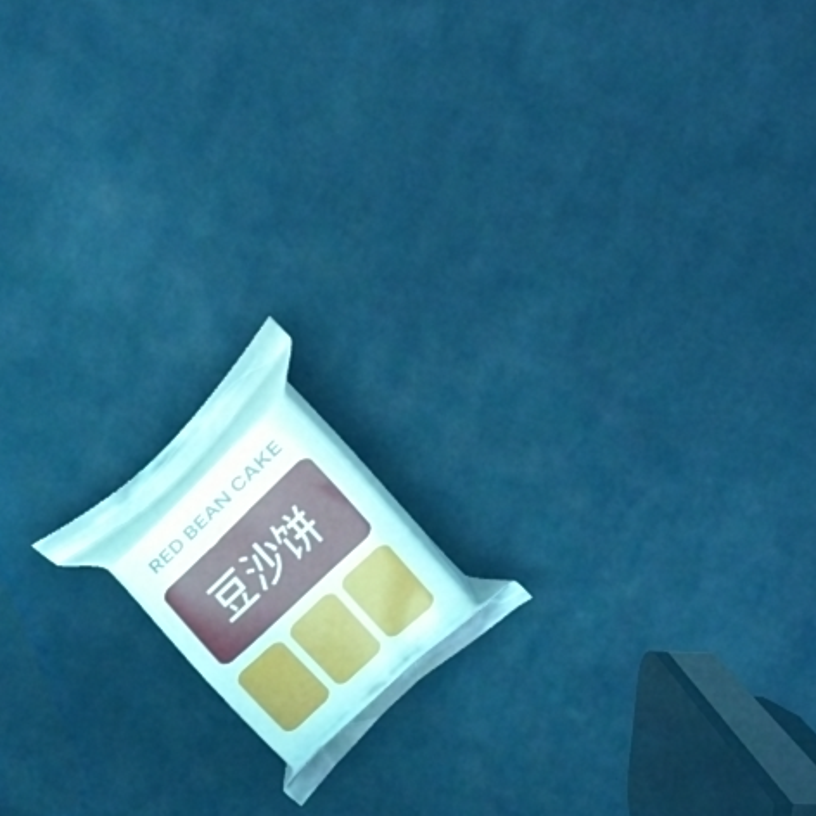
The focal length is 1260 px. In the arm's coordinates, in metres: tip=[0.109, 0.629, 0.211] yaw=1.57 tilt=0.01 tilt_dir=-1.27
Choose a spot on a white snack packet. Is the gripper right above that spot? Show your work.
White snack packet: pixel (334, 621)
Where the gripper would land: (263, 385)
Error right in the image ≈ 0.021 m
Error up in the image ≈ -0.065 m
Image right, in the arm's axes = (cos(yaw), sin(yaw)) = (cos(1.57), sin(1.57)) = (0.001, 1.000)
Image up, in the arm's axes = (-sin(yaw), cos(yaw)) = (-1.000, 0.001)
Move = error right × image right + error up × image up = 0.021 × (0.001, 1.000) + (-0.065) × (-1.000, 0.001) = (0.065, 0.021) m
Goal = tip + move = (0.109, 0.629) + (0.065, 0.021) = (0.174, 0.650) m
Length of the move = √(0.065² + 0.021²) = 0.068 m
Lined up (within 0.02 m)? 0.068 ≥ 0.02, so no
